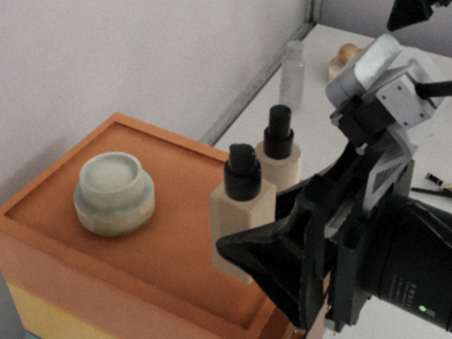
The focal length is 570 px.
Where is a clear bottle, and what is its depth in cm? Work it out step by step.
Pixel: (295, 86)
Opposite edges: (280, 83), (304, 85)
Size in pixels = √((304 - 280)² + (85 - 83)²) = 24 px
Physical size ≈ 3.8 cm
Depth = focal length × physical size / size in pixels = 570 × 3.8 / 24 = 90.2 cm
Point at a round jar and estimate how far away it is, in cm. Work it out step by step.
Pixel: (103, 180)
Opposite edges: (114, 152), (114, 236)
Size in pixels = 236 - 152 = 84 px
Physical size ≈ 6.5 cm
Depth = focal length × physical size / size in pixels = 570 × 6.5 / 84 = 44.1 cm
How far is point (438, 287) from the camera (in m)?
0.273
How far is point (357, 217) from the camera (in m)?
0.274
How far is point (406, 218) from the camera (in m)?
0.274
